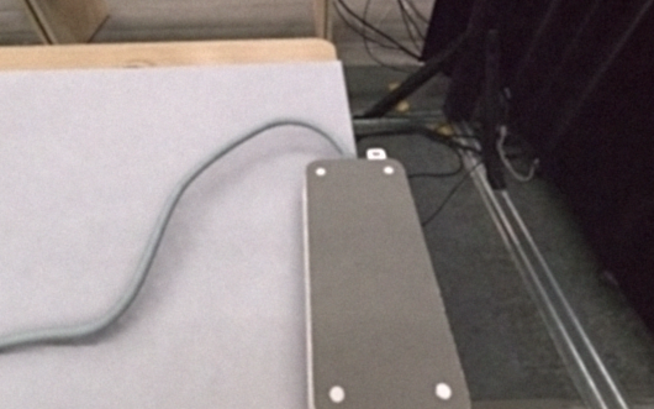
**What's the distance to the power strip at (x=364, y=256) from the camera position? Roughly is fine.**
Around 0.21 m

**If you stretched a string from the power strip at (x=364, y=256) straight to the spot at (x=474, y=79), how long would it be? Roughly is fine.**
Around 1.21 m

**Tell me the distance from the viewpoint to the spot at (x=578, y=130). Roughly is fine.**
Around 1.08 m

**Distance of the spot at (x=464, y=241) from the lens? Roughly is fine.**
Around 1.05 m

